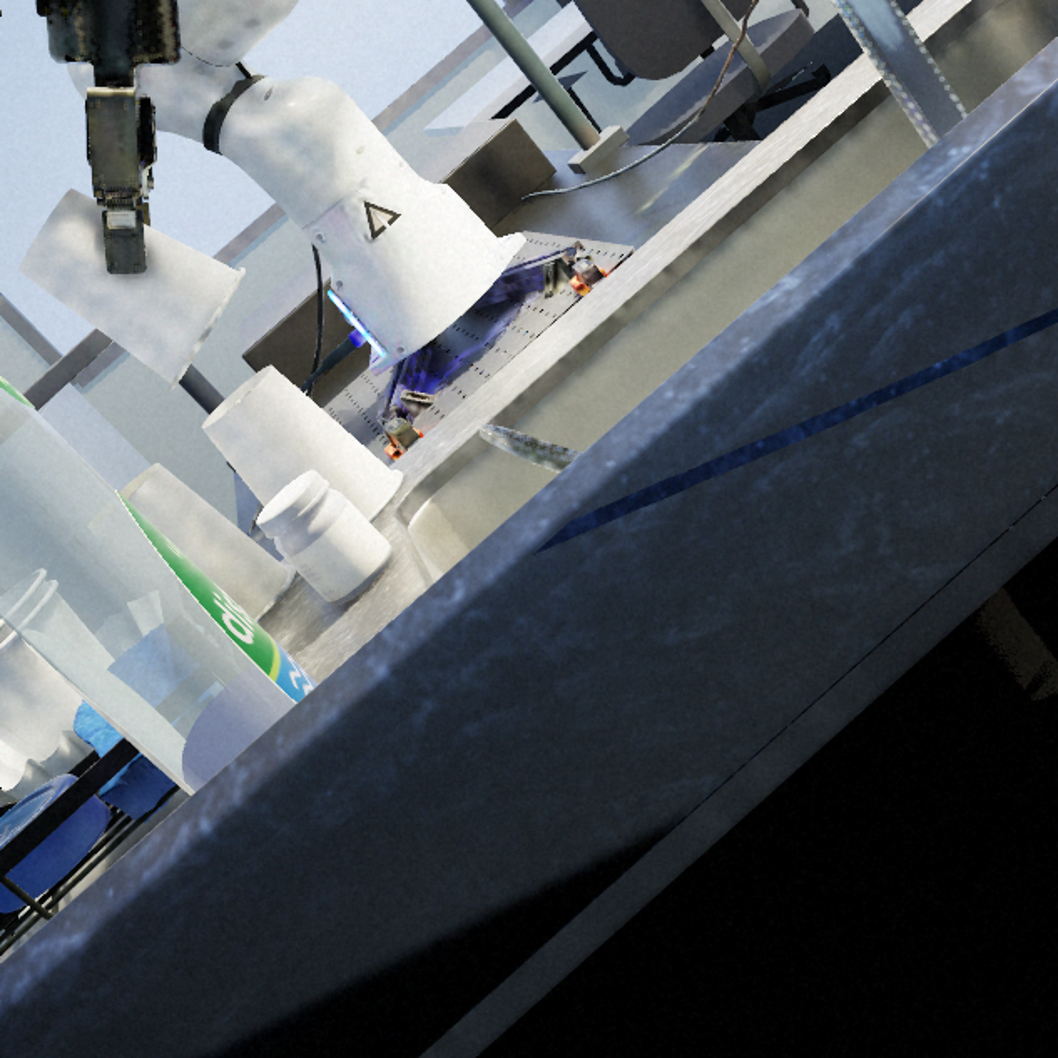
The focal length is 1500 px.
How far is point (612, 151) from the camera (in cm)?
177.5
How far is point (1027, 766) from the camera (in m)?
0.48
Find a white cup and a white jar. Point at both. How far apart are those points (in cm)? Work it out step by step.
White cup: pixel (72, 248), depth ≈ 87.1 cm
White jar: pixel (333, 532), depth ≈ 83.5 cm
Offset in the image plane ≈ 22.8 cm
Depth offset = 87.1 − 83.5 = 3.6 cm
Distance = √(offset in the image plane² + depth offset²) = √(22.8² + 3.6²) = 23.1 cm
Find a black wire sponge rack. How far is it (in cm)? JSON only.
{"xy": [74, 798], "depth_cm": 65.4}
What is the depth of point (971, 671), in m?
0.46
